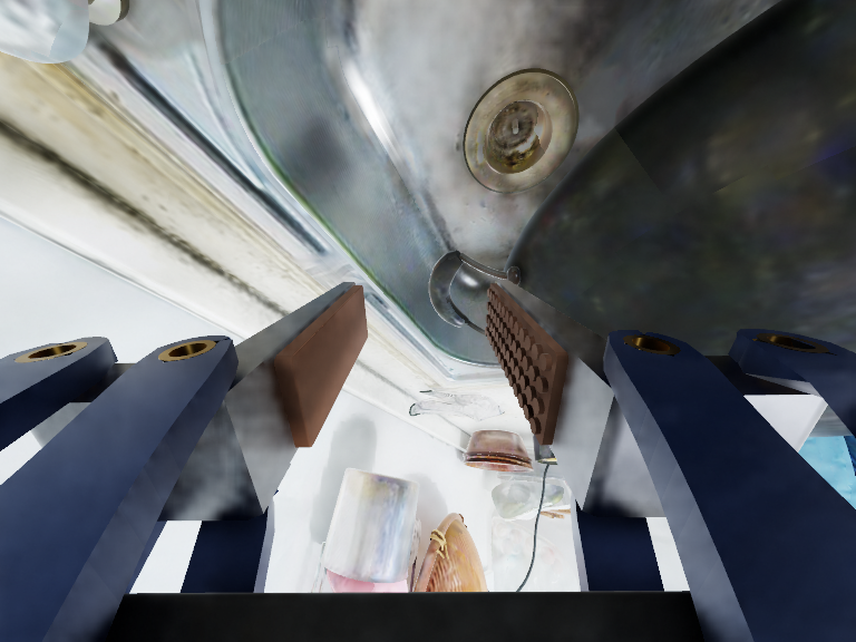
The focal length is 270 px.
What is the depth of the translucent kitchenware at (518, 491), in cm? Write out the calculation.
Actual span ≈ 10.9 cm
Edge pixels: (511, 476), (528, 514)
Apparent span = √((528 − 511)² + (514 − 476)²) = 42 px
Depth = focal length × actual span / apparent span = 270 × 10.9 / 42 = 70.1 cm
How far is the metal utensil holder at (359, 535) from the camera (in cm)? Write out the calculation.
Actual span ≈ 8.8 cm
Edge pixels: (330, 529), (411, 546)
Apparent span = √((411 − 330)² + (546 − 529)²) = 83 px
Depth = focal length × actual span / apparent span = 270 × 8.8 / 83 = 28.6 cm
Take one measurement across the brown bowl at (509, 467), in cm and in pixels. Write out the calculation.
Actual span ≈ 15.1 cm
Edge pixels: (463, 459), (531, 466)
Apparent span = √((531 − 463)² + (466 − 459)²) = 68 px
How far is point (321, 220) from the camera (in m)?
0.20
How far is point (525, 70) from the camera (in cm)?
22.8
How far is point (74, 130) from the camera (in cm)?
15.5
